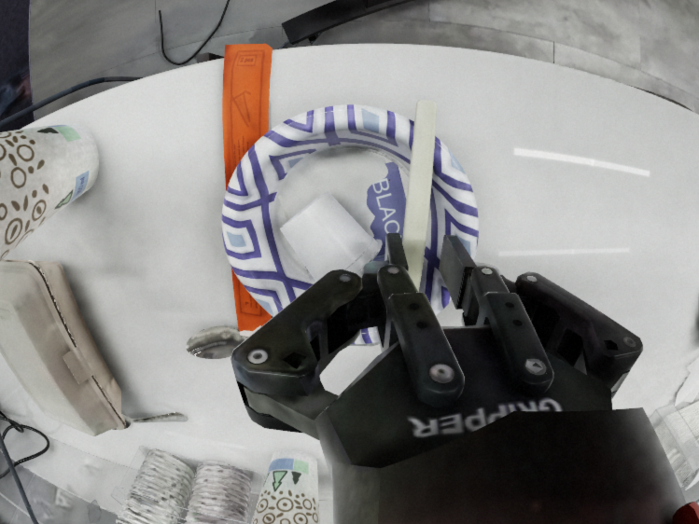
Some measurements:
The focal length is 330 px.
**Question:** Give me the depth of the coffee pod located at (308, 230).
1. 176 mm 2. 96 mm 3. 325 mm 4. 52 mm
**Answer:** 1

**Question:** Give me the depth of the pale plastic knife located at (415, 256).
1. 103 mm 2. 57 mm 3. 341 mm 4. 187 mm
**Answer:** 4

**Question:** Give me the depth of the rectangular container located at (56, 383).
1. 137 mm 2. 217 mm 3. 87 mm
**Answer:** 2

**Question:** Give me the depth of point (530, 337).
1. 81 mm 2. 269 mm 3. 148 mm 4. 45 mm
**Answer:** 1

